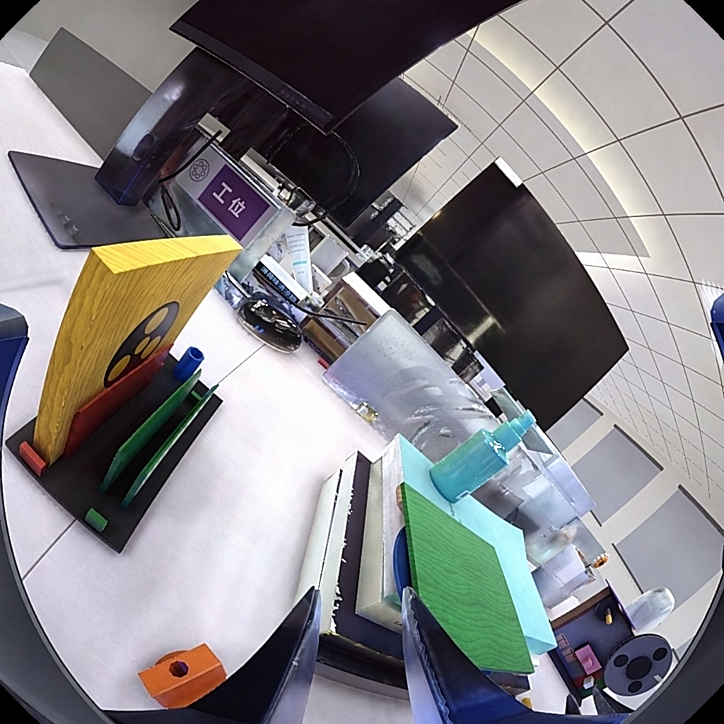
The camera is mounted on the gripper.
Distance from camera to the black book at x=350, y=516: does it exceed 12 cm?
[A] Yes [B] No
A
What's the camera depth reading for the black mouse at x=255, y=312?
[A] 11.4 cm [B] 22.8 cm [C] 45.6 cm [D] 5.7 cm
C
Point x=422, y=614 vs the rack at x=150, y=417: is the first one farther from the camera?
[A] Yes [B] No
B
